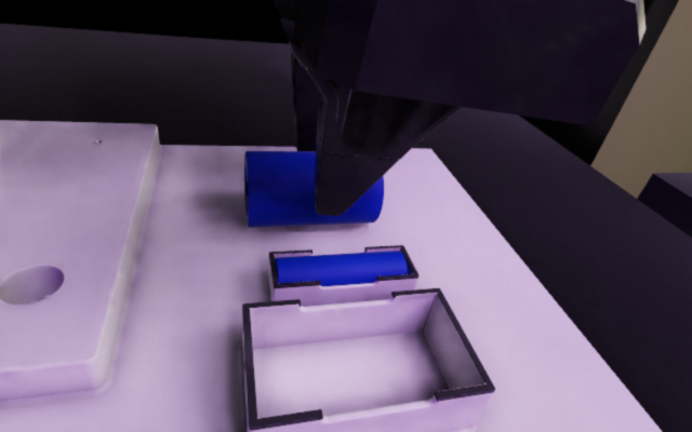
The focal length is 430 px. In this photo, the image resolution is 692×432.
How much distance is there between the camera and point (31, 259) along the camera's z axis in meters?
0.14

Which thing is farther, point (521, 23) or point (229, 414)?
point (229, 414)

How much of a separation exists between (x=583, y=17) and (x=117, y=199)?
6.61 inches

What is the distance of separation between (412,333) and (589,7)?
11.5cm

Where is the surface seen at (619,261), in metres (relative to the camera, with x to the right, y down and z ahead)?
(0.140, 0.024, 0.219)

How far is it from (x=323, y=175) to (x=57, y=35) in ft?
1.24

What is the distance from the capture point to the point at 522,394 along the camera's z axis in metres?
0.14

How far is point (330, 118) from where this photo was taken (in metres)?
0.13

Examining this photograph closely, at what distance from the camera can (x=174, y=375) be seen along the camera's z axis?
12.9cm

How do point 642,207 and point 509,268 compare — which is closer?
point 509,268

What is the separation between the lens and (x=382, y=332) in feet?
0.49

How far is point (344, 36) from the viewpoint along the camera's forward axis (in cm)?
6.7

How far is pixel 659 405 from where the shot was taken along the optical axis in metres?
0.15

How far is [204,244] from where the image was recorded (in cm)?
17.8

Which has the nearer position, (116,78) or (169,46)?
(116,78)

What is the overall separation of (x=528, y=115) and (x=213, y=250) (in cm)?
13.4

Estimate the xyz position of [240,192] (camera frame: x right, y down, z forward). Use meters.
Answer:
(-0.052, -0.012, 0.212)
